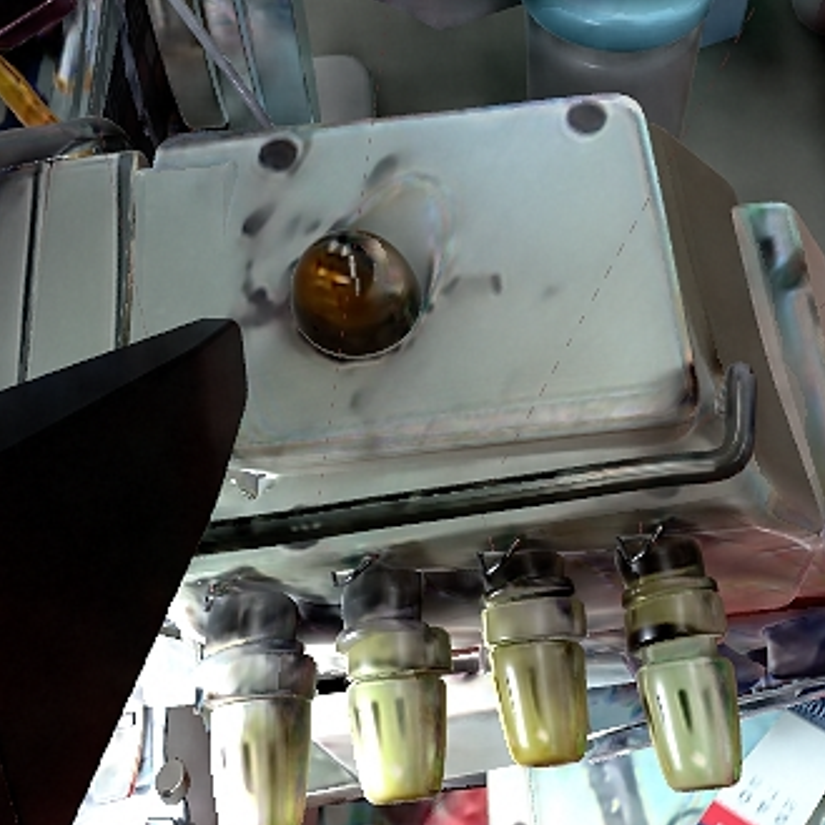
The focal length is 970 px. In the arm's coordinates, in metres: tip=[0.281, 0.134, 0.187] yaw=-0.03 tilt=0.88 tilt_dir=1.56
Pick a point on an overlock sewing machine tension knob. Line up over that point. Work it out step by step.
Overlock sewing machine tension knob: pixel (705, 738)
Spot straight below the gripper: (587, 567)
Offset right in the image ≈ 0.022 m
Offset up in the image ≈ -0.034 m
Image right, in the arm's axes = (cos(yaw), sin(yaw)) = (cos(-0.03), sin(-0.03)) = (1.000, -0.030)
Image up, in the arm's axes = (-sin(yaw), cos(yaw)) = (0.030, 1.000)
Move = offset right · image right + offset up · image up = 0.022 · (1.000, -0.030) + (-0.034) · (0.030, 1.000) = (0.021, -0.035) m
New position = tip + move = (0.281, 0.134) + (0.021, -0.035) = (0.302, 0.099) m
Distance to move = √(0.021² + (-0.035)²) = 0.041 m
Lined up already (within 0.02 m)? 0.041 ≥ 0.02, so no
